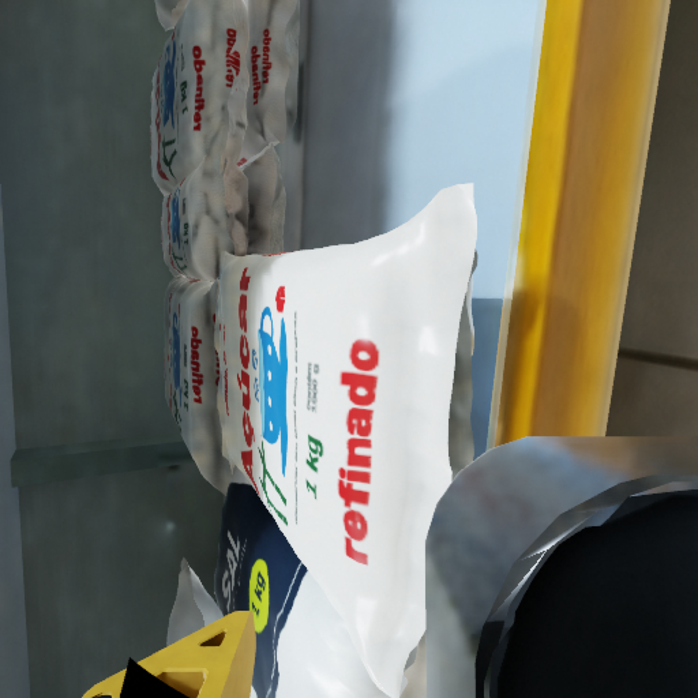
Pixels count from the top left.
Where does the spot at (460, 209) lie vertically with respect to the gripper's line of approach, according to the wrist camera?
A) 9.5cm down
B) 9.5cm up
B
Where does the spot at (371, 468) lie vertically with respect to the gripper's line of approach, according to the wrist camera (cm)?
1.4cm up
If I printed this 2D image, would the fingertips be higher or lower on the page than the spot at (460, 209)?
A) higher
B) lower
B
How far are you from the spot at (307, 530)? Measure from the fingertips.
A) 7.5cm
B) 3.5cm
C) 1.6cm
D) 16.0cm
A
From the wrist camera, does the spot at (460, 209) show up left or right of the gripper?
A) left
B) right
B
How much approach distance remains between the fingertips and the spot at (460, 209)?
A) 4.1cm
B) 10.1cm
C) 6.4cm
C
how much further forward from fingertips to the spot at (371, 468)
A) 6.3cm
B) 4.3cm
B
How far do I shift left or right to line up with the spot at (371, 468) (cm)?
0.9cm left
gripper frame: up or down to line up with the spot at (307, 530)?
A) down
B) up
A
